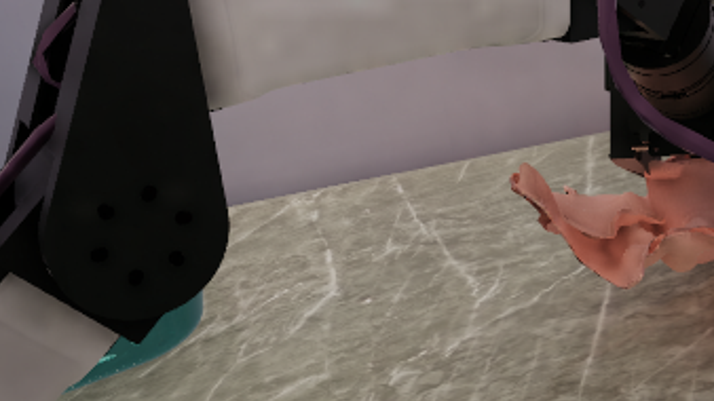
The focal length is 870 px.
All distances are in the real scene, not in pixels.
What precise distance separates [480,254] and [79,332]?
0.516 metres

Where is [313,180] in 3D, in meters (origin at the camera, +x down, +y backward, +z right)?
(-0.024, -1.042, -0.050)

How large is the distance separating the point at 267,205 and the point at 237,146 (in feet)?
0.249

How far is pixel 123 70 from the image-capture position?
29.9 centimetres

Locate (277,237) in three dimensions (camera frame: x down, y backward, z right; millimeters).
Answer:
(40, -940, -83)

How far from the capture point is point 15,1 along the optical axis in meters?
0.968

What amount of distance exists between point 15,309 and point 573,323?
44.7cm

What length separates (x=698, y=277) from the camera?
0.674 metres

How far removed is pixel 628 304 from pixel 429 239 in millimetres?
241

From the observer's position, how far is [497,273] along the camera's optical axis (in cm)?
75.8

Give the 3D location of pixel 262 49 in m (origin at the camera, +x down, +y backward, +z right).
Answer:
(-0.057, -0.335, -0.035)

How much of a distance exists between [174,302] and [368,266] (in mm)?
506

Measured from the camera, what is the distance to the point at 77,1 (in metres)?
0.330

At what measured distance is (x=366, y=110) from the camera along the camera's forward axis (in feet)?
3.307

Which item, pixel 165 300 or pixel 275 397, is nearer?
pixel 165 300

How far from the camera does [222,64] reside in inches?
12.81

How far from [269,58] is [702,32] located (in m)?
0.238

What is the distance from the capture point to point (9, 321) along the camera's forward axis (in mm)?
317

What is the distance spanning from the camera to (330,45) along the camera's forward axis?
0.352 m
